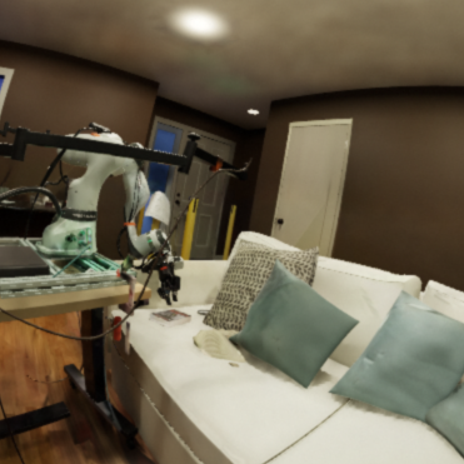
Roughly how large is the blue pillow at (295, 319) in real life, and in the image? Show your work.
Physical size ≈ 29.2 cm
Edges: (265, 361), (316, 292)
Size in the image = sqrt((316 - 265)^2 + (361 - 292)^2) = 86 px
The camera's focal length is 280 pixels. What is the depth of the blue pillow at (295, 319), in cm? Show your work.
Distance from the camera = focal length * physical size / size in the image = 280 * 29.2 / 86 = 95.1 cm
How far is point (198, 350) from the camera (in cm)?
91.1
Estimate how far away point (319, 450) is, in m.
0.522
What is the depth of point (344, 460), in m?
0.478
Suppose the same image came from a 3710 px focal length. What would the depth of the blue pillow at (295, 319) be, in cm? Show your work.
Distance from the camera = focal length * physical size / size in the image = 3710 * 29.2 / 86 = 1259.7 cm
